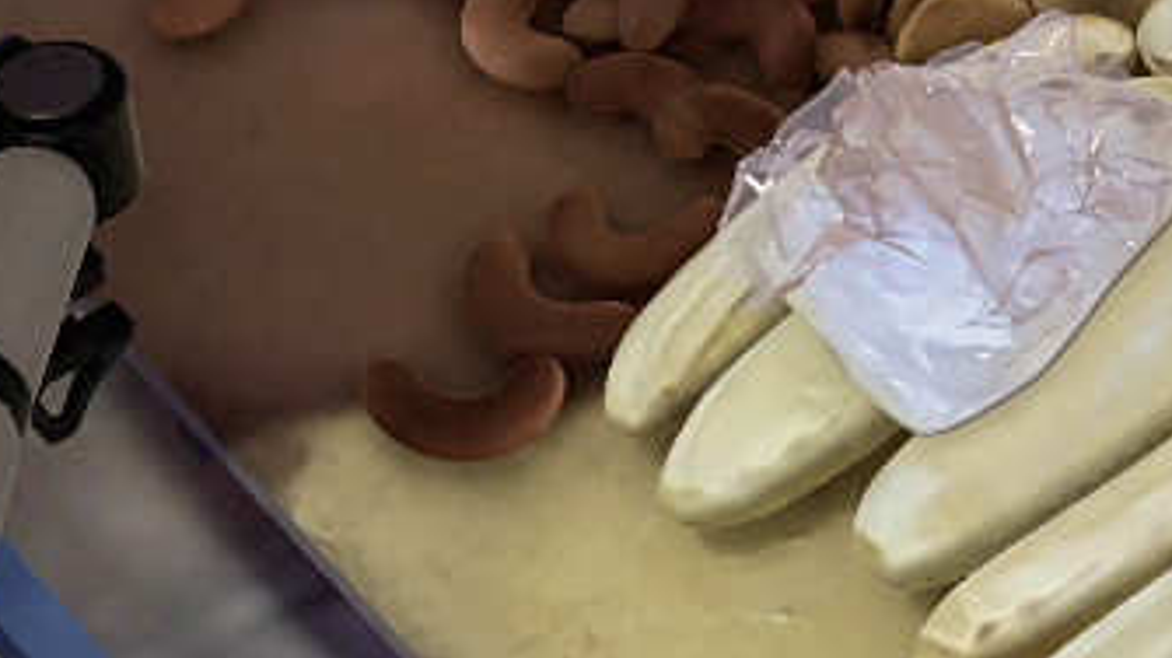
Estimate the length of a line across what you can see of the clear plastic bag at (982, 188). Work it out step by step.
True span ≈ 14.9 cm
Opposite edges: (871, 65), (1080, 297)
Apparent span = sqrt((1080 - 871)^2 + (297 - 65)^2) = 312 px
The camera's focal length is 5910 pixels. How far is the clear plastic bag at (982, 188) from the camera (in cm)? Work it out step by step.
Depth = focal length * true span / apparent span = 5910 * 14.9 / 312 = 282.2 cm
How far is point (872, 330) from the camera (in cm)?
276.7
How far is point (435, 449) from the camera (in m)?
2.837
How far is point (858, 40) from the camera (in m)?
2.980
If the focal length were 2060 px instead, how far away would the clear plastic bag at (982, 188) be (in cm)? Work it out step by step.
Depth = focal length * true span / apparent span = 2060 * 14.9 / 312 = 98.4 cm
